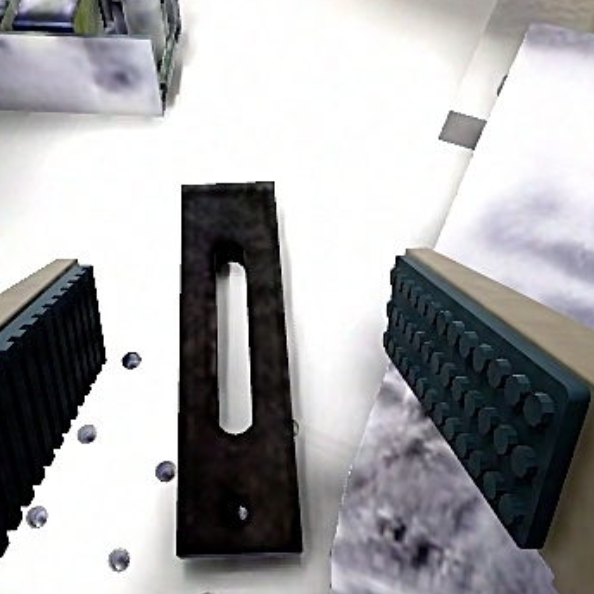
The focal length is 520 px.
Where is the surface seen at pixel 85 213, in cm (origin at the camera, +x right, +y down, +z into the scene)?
(-7.3, -2.8, 17.7)

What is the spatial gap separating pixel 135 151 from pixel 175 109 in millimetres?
25

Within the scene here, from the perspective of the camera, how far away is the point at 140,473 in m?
0.130

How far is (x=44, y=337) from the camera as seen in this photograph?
0.219 ft

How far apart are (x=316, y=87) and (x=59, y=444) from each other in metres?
0.184

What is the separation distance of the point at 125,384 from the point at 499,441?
4.47 inches

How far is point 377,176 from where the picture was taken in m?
0.196

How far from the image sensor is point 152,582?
0.116m

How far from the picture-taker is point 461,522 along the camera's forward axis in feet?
0.425

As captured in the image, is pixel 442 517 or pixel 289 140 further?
pixel 289 140

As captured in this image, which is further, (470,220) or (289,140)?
(289,140)

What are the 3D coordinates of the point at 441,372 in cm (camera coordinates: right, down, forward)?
(1.9, 1.1, 7.4)

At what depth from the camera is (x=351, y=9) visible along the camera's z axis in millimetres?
246

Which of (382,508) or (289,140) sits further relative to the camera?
(289,140)

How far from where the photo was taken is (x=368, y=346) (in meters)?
0.159

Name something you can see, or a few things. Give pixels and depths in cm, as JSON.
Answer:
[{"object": "dark slotted bar", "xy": [232, 228], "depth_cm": 16.5}]

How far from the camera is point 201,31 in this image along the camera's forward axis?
23.3 cm

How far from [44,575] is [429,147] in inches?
7.30
